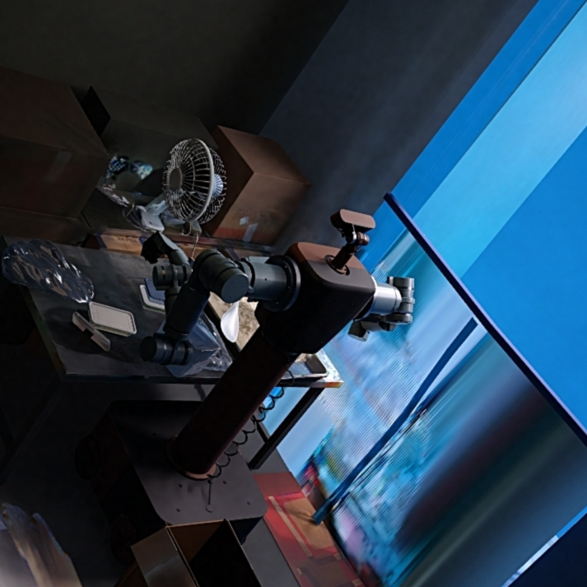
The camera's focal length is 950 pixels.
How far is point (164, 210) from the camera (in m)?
3.632
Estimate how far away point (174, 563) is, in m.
2.773
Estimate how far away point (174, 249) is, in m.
2.965
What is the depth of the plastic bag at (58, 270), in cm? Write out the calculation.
Physical span ≈ 29.2 cm
Edges: (3, 253), (91, 280)
Apparent span = √((91 - 3)² + (280 - 253)²) = 92 px
Distance from the camera = focal length · physical span / apparent span = 950 · 29.2 / 92 = 301.5 cm
